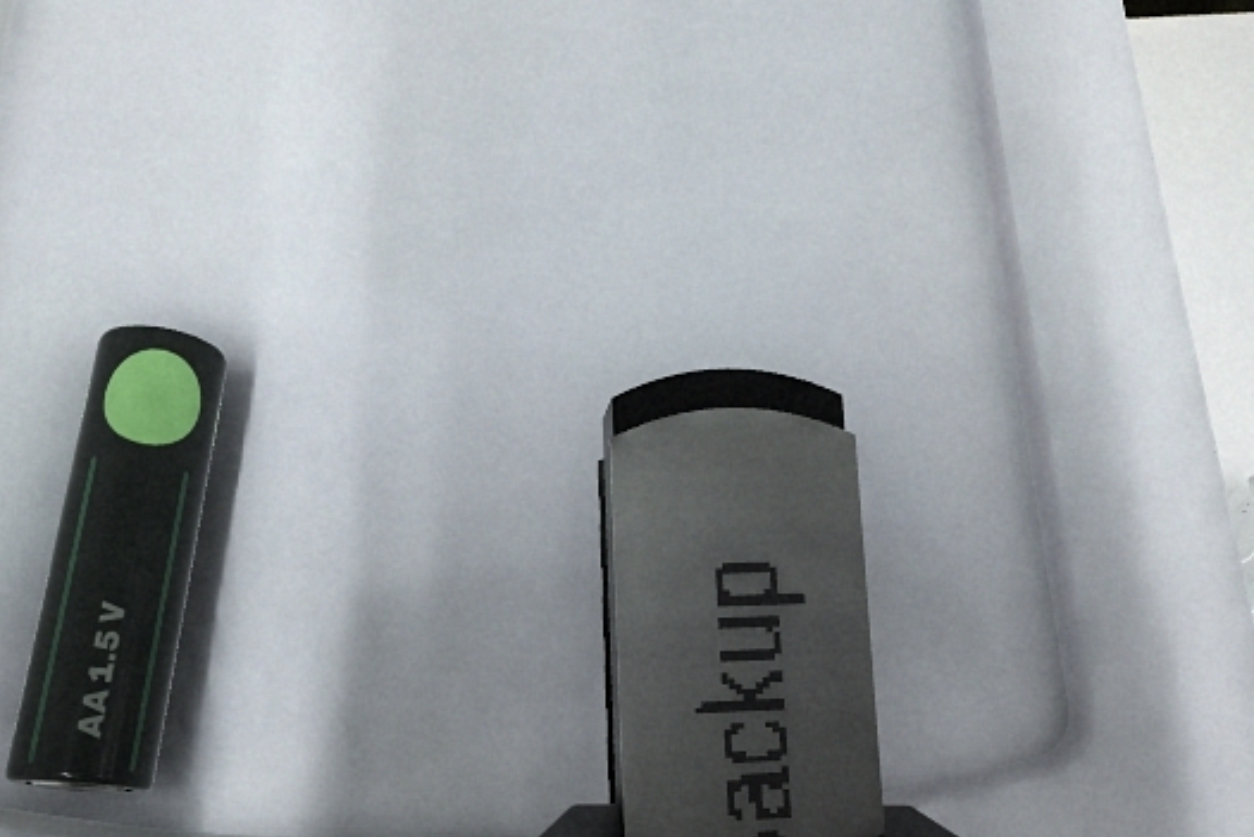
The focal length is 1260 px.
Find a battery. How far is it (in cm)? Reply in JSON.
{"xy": [137, 573], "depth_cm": 13.1}
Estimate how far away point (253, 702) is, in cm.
14.3
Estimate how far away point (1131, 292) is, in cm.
15.9
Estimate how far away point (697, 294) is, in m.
0.162
